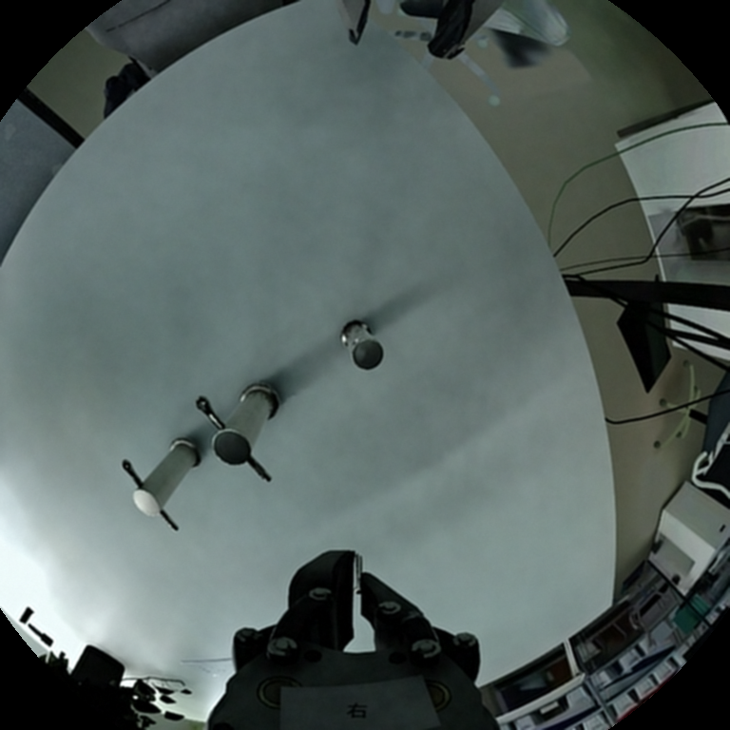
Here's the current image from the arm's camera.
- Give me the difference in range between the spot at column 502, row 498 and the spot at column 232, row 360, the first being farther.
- 0.052 m
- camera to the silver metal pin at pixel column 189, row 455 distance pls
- 0.182 m
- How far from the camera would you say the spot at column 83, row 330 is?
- 0.162 m
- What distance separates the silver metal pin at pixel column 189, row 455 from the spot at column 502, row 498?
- 0.259 m
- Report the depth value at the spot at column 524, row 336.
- 0.201 m
